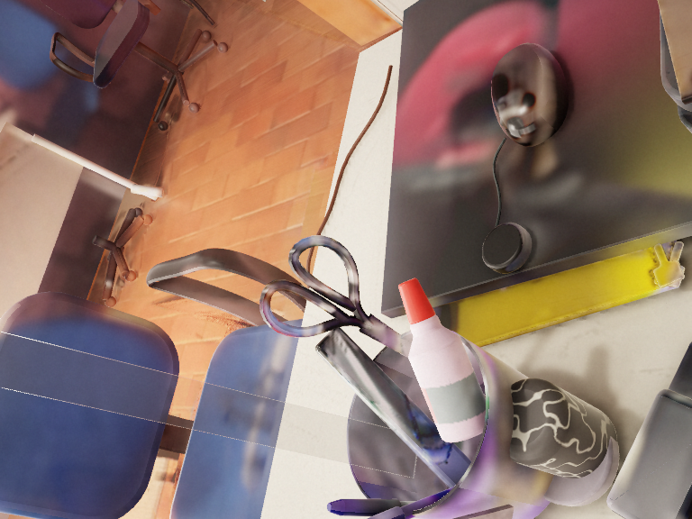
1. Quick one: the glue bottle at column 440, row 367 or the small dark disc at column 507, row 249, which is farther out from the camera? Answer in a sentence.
It's the small dark disc.
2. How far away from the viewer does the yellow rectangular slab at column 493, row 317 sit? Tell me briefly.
52.3 centimetres, roughly.
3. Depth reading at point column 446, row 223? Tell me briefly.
About 58.1 centimetres.
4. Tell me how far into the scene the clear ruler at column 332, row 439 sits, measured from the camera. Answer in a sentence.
I'd say 44.0 centimetres.
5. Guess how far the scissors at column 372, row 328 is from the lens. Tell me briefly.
Close to 45.5 centimetres.
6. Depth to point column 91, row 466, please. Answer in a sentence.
It's 130.9 centimetres away.
